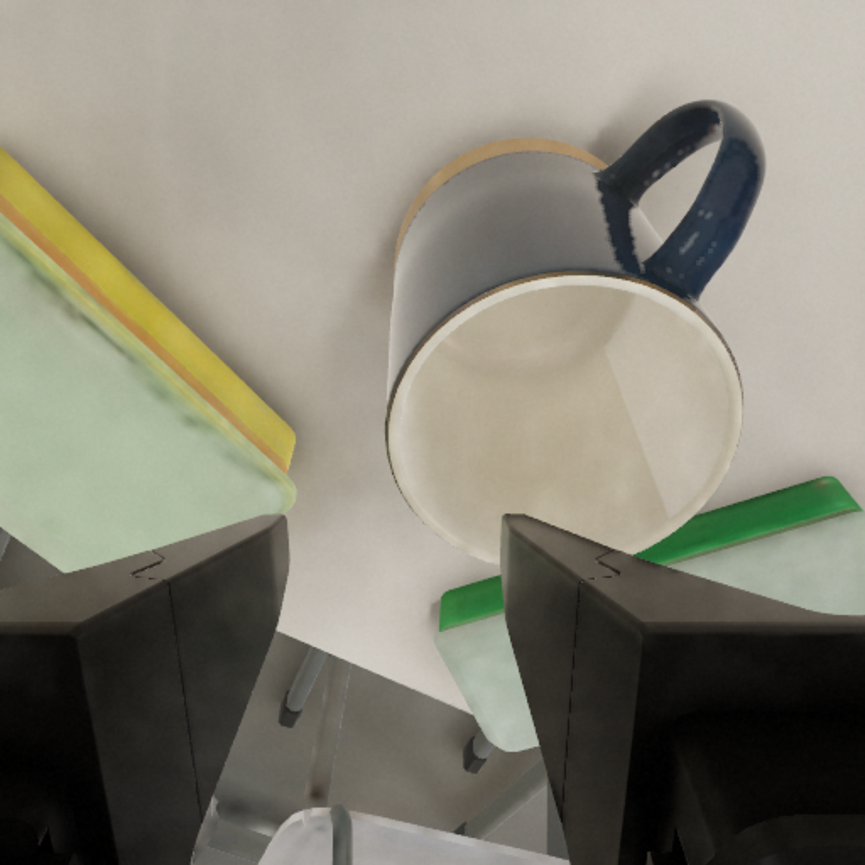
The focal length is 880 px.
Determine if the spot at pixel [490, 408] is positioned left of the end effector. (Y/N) N
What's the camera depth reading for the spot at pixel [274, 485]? 27.3 centimetres
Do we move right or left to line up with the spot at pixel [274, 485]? left
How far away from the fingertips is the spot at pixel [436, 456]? 7.2 centimetres
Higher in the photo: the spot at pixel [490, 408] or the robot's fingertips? the spot at pixel [490, 408]
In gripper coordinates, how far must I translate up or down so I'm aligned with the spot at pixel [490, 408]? down 2.1 centimetres
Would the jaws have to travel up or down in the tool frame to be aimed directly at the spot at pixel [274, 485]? down
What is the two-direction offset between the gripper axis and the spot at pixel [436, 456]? right 0.8 centimetres, then down 1.7 centimetres
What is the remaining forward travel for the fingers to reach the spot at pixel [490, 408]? 11.3 centimetres
